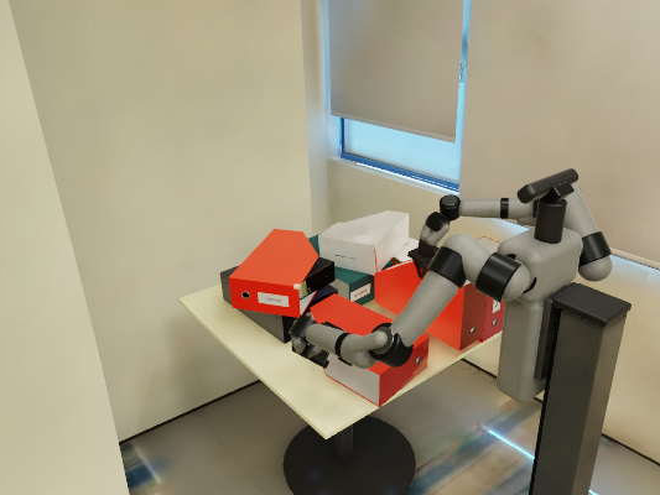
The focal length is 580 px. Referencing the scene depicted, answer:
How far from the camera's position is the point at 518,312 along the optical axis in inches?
52.69

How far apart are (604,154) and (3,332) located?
2.088 meters

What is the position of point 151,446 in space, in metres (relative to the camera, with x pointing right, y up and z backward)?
(-0.795, -0.886, -2.611)

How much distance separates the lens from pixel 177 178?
2.370 m

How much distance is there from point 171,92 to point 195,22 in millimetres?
273

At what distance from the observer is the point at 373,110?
299.4 centimetres

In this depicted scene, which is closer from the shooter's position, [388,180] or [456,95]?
[456,95]

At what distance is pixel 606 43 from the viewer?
203.6 cm

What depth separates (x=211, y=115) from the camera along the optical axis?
2369 mm

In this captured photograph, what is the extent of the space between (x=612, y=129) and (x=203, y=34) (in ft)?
5.117

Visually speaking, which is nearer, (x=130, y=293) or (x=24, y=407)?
(x=24, y=407)

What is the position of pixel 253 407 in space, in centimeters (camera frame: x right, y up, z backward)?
(-37.0, -77.3, -282.0)

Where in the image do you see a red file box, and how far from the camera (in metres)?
(251, 285), 1.895 metres

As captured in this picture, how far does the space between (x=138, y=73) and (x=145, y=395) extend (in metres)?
1.387

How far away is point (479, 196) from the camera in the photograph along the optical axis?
2662mm

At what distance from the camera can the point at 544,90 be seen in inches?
89.29

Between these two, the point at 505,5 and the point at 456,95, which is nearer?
the point at 505,5

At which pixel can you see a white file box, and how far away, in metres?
(356, 238), 2.134 metres

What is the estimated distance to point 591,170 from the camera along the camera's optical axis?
221.5 cm
